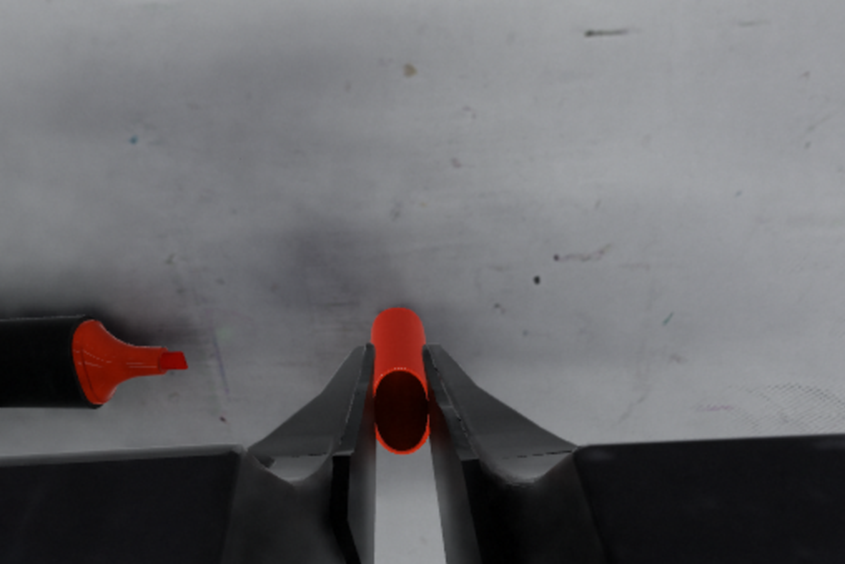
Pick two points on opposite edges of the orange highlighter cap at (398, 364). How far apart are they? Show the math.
True size ≈ 3.9 cm
Edge pixels: (396, 307), (403, 454)
Size in pixels = √((403 - 396)² + (454 - 307)²) = 147 px
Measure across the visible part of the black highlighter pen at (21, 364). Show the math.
True size ≈ 2.6 cm
Edge pixels: (21, 317), (21, 407)
Size in pixels = 407 - 317 = 90 px
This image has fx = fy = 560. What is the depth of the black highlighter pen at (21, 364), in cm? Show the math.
Distance = focal length · true size / size in pixels = 560 · 2.6 / 90 = 16.2 cm
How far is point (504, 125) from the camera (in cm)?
14.5
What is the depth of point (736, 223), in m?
0.15
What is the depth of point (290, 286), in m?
0.16
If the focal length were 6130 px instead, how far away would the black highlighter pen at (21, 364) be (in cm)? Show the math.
Distance = focal length · true size / size in pixels = 6130 · 2.6 / 90 = 177.1 cm
